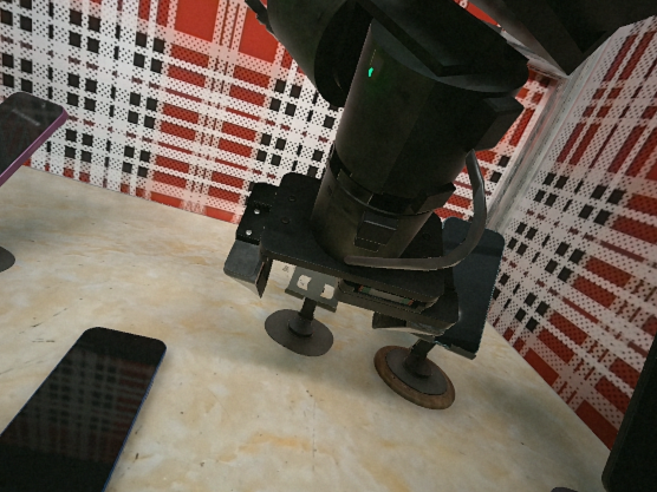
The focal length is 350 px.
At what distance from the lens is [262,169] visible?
0.727m

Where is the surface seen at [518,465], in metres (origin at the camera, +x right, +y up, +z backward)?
(0.176, -0.208, -0.351)

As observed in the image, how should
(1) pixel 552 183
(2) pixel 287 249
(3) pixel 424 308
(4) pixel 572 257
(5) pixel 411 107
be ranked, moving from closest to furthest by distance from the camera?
(5) pixel 411 107 < (2) pixel 287 249 < (3) pixel 424 308 < (4) pixel 572 257 < (1) pixel 552 183

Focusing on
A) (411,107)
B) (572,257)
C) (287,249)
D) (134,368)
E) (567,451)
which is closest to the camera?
(411,107)

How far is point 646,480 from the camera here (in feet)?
0.904

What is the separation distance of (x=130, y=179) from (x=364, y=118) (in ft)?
2.325

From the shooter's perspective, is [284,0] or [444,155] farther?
[284,0]

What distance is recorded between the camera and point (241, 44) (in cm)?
62.5

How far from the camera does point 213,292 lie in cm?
43.3

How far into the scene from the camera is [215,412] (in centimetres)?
27.5

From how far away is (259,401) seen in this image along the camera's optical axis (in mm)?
302

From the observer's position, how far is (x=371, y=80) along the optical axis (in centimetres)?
12.5

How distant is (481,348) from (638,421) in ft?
0.886

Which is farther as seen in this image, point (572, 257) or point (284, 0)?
point (572, 257)

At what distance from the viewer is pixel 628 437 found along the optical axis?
283mm

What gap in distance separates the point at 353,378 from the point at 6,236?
0.439 metres

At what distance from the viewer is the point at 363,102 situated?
131 millimetres

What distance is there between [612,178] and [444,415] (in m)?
0.474

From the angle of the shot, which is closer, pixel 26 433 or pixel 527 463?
pixel 26 433

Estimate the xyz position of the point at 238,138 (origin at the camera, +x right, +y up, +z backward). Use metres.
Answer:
(-0.186, 0.216, -0.695)

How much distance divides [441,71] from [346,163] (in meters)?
0.050

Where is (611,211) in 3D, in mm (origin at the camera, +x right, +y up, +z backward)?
(420, 51, -583)

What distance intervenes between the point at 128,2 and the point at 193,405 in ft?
2.174
